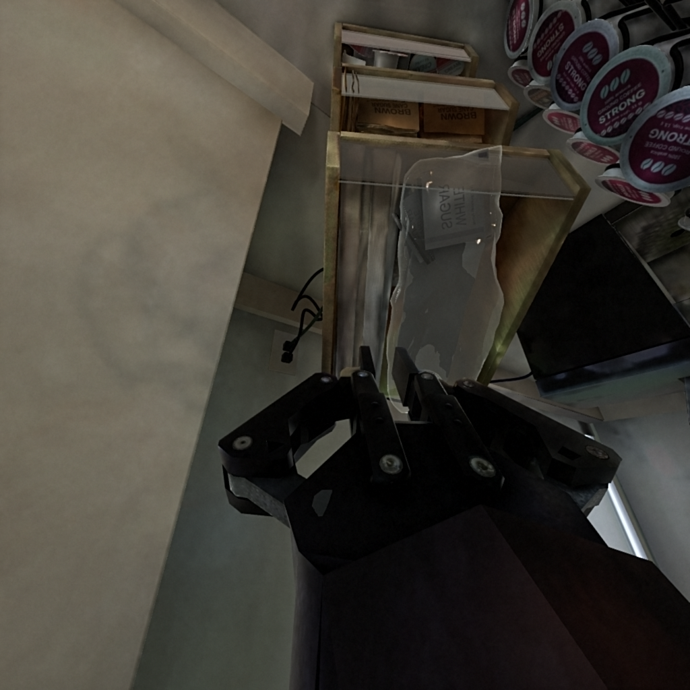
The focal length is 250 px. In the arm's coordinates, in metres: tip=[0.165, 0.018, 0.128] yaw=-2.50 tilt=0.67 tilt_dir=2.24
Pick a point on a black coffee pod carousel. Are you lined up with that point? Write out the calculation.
Black coffee pod carousel: at (662, 13)
Going straight down, the gripper lands at: (373, 270)
Offset right in the picture ~ 0.179 m
Offset up in the picture ~ 0.123 m
Picture right, in the arm's axes = (cos(yaw), sin(yaw)) = (cos(-2.50), sin(-2.50)) = (-0.801, -0.598)
Picture up, in the arm's axes = (-sin(yaw), cos(yaw)) = (0.598, -0.801)
Move = offset right * picture right + offset up * picture up = 0.179 * (-0.801, -0.598) + 0.123 * (0.598, -0.801) = (-0.070, -0.206) m
New position = tip + move = (0.165, 0.018) + (-0.070, -0.206) = (0.095, -0.188) m
Length of the move = sqrt((-0.070)**2 + (-0.206)**2) = 0.218 m
Lined up (within 0.02 m)? 0.218 >= 0.02, so no
